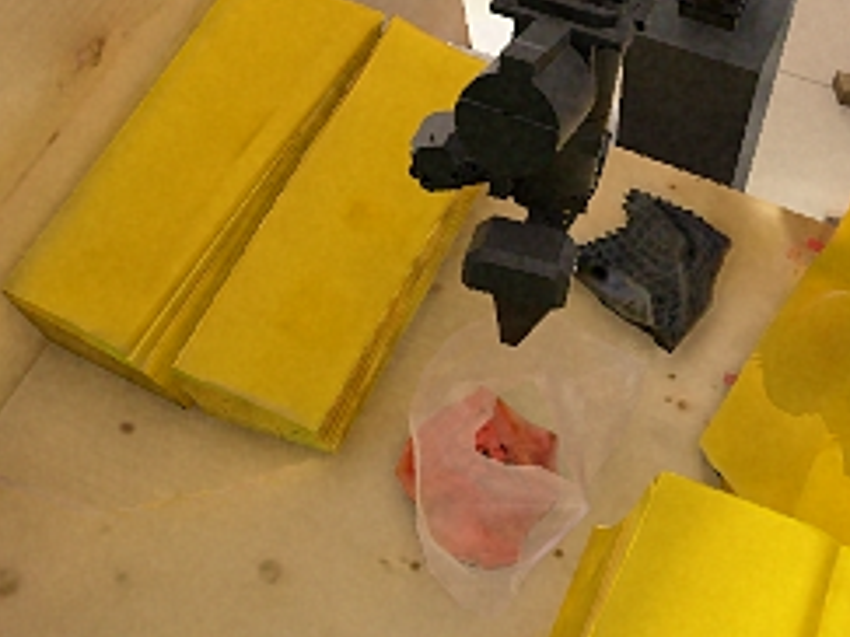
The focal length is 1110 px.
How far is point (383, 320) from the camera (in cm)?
86.7
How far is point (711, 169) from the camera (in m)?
1.23
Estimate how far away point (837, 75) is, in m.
1.54
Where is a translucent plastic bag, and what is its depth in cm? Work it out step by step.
Position in the image: (561, 365)
Edges: (441, 583), (563, 315)
Apparent span = sqrt((563 - 441)**2 + (583 - 315)**2) = 294 px
Physical span ~ 22.1 cm
Distance from the camera = focal length * physical span / apparent span = 1110 * 22.1 / 294 = 83.4 cm
